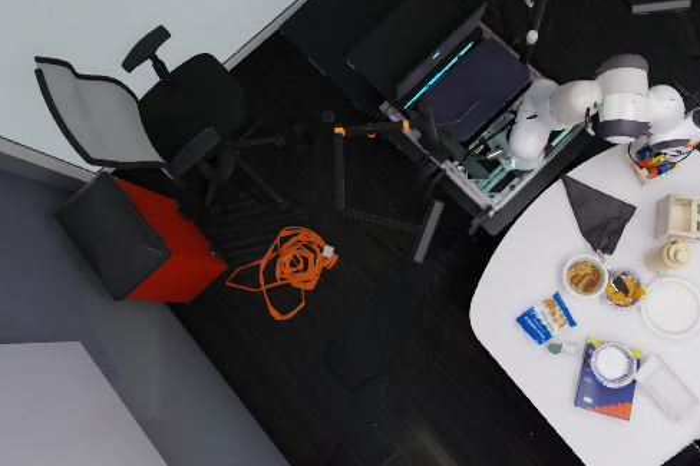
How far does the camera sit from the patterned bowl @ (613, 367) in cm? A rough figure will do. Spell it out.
one hundred eighty-nine centimetres
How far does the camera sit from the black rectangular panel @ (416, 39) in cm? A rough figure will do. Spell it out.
one hundred ninety-nine centimetres
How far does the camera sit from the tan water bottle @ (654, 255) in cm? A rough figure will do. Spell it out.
one hundred eighty-eight centimetres
